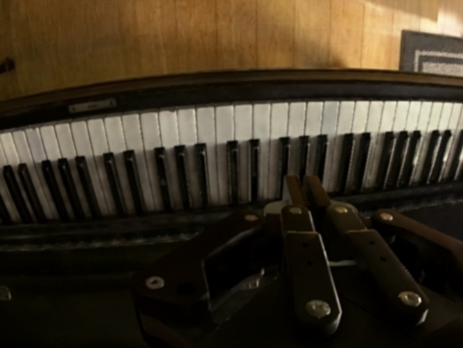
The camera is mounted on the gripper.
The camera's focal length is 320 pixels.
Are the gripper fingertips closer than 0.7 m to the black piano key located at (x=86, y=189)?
yes
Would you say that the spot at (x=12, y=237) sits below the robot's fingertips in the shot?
yes
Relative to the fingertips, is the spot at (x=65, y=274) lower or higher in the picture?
lower
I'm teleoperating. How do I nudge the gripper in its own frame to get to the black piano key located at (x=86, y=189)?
0.247 m to the left, then 0.091 m down, then 0.216 m forward
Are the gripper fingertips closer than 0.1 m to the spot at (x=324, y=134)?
no
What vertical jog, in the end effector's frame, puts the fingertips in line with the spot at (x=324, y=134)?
0.038 m down
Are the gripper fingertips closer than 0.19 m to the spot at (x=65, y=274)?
no
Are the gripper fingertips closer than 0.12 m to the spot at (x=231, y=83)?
no
